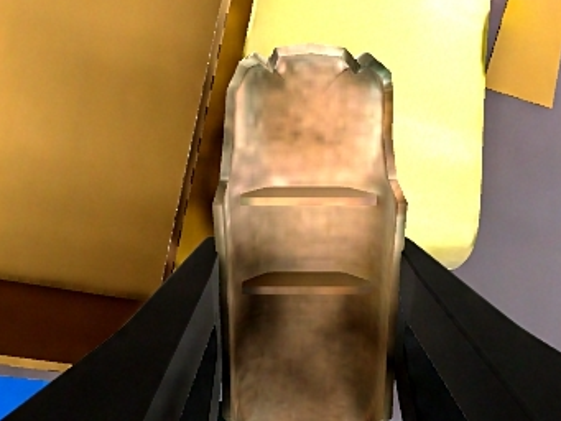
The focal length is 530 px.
How far is point column 58, row 347 from me, looking through this camera, in cm? Reply in plain English.
=> That's 15.7 cm.
Does point column 494, row 316 or the tan elongated plastic shell seen at column 313, row 395 sit farther from the camera? Reply in plain English.
=> My answer is the tan elongated plastic shell seen at column 313, row 395.
Straight-line distance, the tan elongated plastic shell seen at column 313, row 395 to point column 183, row 66, in cm? Reply in plain English.
=> I get 14.7 cm.
What's the z-distance of point column 183, row 66 from the camera, in cm? Reply in plain English.
=> Roughly 21.3 cm.
From the camera, how far is point column 384, row 12, in cm? Reply in plain English.
=> I'd say 20.0 cm.
